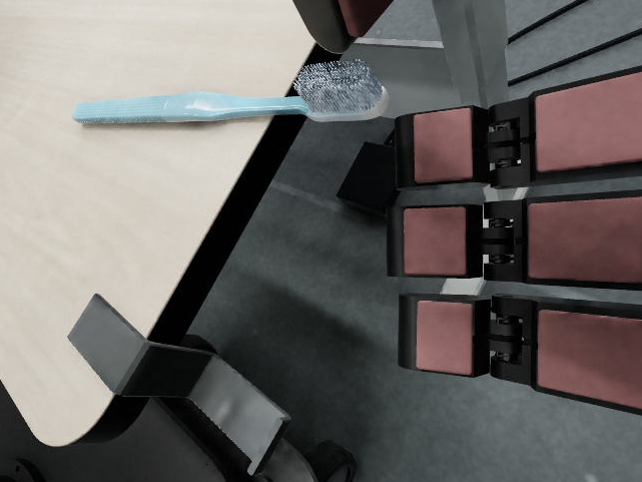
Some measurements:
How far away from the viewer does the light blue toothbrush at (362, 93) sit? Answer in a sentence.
By my estimate, the light blue toothbrush at (362, 93) is 124 mm from the camera.
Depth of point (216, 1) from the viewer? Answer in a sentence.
In this image, the depth of point (216, 1) is roughly 205 mm.
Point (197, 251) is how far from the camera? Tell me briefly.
The camera sees point (197, 251) at a depth of 147 mm.
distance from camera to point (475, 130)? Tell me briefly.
The distance from the camera to point (475, 130) is 138 mm.
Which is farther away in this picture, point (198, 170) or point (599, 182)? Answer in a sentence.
Depth comparison of point (198, 170) and point (599, 182): the farther is point (599, 182).
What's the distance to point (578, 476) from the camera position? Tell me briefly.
The z-distance from the camera to point (578, 476) is 554 mm.
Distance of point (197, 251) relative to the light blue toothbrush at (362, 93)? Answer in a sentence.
Taking depth into account, the light blue toothbrush at (362, 93) and point (197, 251) are 79 mm apart.
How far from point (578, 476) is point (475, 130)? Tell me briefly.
The distance separating point (475, 130) and point (578, 476) is roughly 622 mm.
